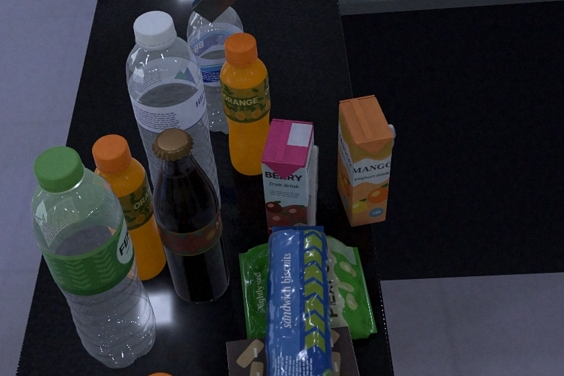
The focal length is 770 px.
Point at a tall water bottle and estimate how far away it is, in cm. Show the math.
Location: (105, 249)
Opposite edges: (56, 284), (134, 252)
Span in pixels = √((134 − 56)² + (284 − 252)²) = 84 px
Actual span ≈ 6.0 cm
Depth = focal length × actual span ÷ span in pixels = 770 × 6.0 ÷ 84 = 55.0 cm
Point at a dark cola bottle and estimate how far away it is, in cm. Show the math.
Location: (188, 268)
Opposite edges: (159, 236), (221, 221)
Span in pixels = √((221 − 159)² + (236 − 221)²) = 64 px
Actual span ≈ 5.2 cm
Depth = focal length × actual span ÷ span in pixels = 770 × 5.2 ÷ 64 = 62.6 cm
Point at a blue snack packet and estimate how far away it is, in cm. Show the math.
Location: (293, 287)
Opposite edges: (266, 327), (330, 326)
Span in pixels = √((330 − 266)² + (327 − 326)²) = 64 px
Actual span ≈ 4.9 cm
Depth = focal length × actual span ÷ span in pixels = 770 × 4.9 ÷ 64 = 59.0 cm
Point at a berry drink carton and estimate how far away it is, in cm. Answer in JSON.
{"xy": [294, 167], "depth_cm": 64.3}
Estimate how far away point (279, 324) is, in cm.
59.2
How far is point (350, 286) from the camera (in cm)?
67.1
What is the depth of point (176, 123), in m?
0.63
